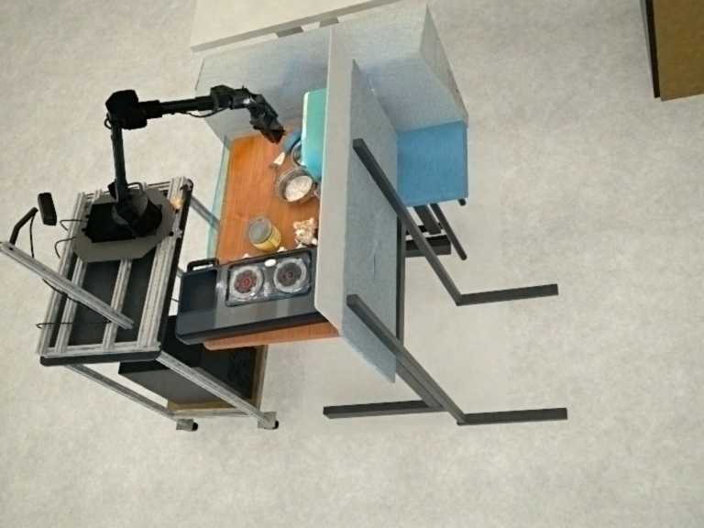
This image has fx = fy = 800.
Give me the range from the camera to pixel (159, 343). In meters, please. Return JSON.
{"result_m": 1.89}

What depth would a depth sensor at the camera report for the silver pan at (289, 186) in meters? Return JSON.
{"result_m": 1.98}

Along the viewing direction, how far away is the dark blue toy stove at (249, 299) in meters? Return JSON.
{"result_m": 1.83}

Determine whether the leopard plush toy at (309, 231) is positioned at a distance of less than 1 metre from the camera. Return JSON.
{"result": false}

